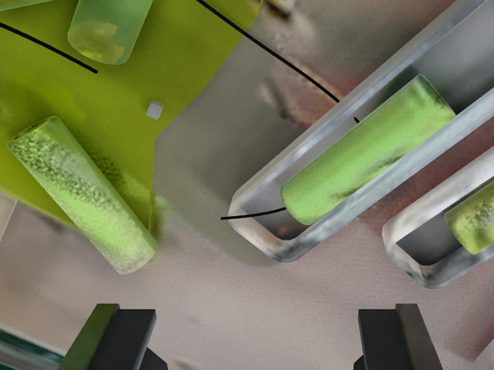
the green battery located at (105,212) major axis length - 5.3 cm
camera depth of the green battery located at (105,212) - 12.7 cm
